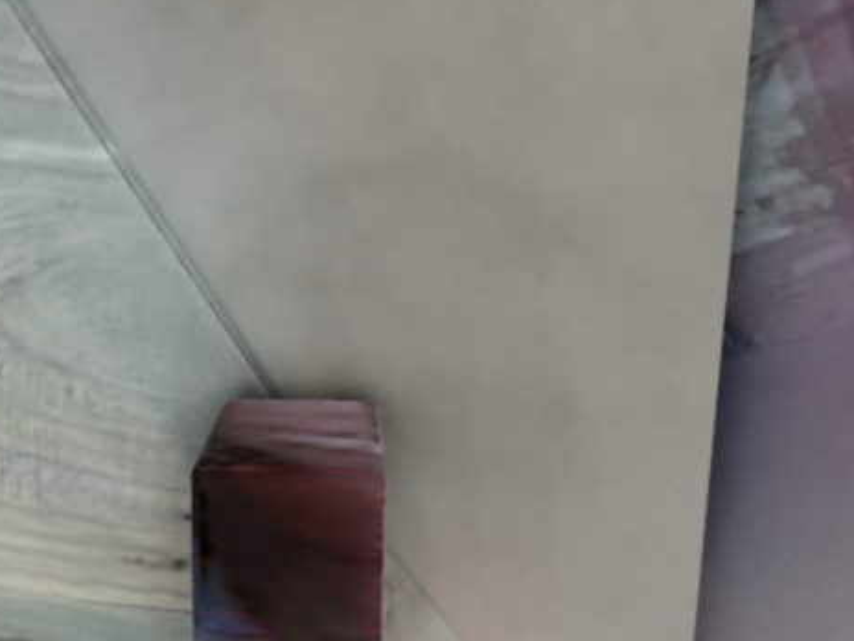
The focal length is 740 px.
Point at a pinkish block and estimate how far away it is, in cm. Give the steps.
Location: (258, 531)
Edges: (193, 618), (384, 618)
Size in the image = 384 − 193 = 191 px
Real size ≈ 4.5 cm
Depth = focal length × real size / size in the image = 740 × 4.5 / 191 = 17.4 cm
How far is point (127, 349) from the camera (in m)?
0.22
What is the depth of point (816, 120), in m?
0.23
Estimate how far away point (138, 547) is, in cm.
22.5
